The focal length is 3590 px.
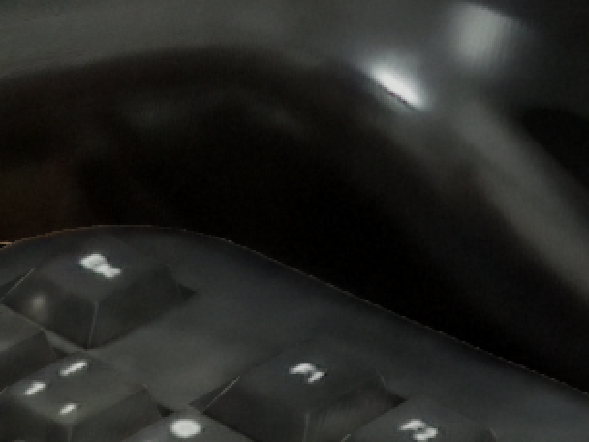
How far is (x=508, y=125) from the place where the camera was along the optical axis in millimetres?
470

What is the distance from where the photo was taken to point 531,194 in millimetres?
466

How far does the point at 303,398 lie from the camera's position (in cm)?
45.1

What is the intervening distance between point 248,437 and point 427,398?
0.023 meters

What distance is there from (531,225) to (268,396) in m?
0.043

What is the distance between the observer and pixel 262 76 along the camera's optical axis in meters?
0.491

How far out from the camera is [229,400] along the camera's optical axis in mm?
454

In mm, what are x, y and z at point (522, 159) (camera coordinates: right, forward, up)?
(30, 467, 8)

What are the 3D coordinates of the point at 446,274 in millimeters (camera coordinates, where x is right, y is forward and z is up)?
(20, 474, -7)

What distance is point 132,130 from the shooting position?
500 mm

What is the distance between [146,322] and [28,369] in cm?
1.9

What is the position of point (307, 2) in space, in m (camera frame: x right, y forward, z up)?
(0.002, 0.492, 0.030)

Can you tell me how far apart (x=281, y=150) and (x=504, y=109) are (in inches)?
1.35

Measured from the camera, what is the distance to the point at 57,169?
505mm

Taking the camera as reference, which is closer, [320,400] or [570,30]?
[320,400]

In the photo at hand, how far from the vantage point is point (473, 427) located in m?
0.445

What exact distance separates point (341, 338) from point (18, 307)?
44mm

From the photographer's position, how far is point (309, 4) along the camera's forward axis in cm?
49.2

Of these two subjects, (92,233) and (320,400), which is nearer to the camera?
(320,400)
